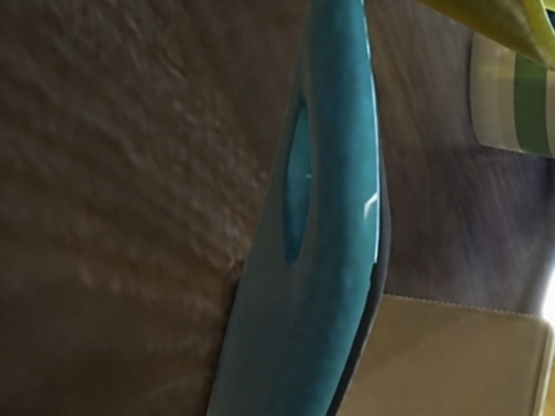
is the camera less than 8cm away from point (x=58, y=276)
nope
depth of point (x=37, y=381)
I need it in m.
0.182m
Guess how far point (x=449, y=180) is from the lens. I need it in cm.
38.6cm
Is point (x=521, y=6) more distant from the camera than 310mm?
nope
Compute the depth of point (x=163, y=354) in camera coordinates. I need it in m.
0.219m
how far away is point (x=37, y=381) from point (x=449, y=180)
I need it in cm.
22.5cm
